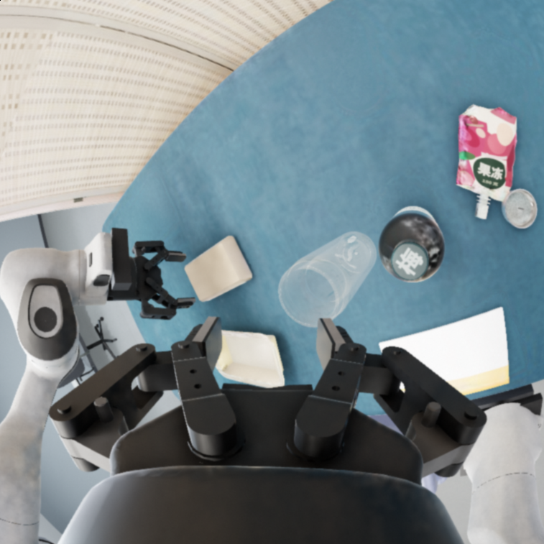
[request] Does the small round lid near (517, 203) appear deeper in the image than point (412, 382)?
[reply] Yes.
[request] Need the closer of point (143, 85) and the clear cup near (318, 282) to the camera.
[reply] The clear cup near (318, 282).
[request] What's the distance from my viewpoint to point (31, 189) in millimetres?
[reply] Approximately 472 mm.
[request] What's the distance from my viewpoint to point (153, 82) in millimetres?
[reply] Approximately 513 mm.
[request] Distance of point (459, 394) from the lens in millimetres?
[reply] Approximately 68 mm.
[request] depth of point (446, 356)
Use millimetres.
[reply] Approximately 342 mm.
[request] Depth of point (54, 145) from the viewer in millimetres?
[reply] Approximately 443 mm.
